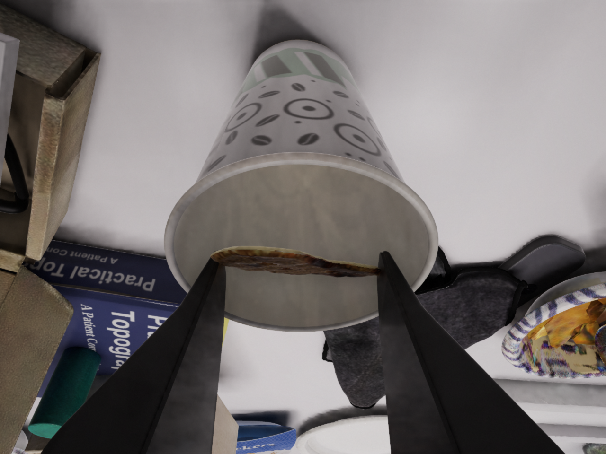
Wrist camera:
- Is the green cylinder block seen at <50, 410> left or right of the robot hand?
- left
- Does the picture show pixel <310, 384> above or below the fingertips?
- below
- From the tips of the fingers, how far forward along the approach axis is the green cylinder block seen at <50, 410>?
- 6.3cm
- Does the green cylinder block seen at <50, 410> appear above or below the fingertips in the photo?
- below
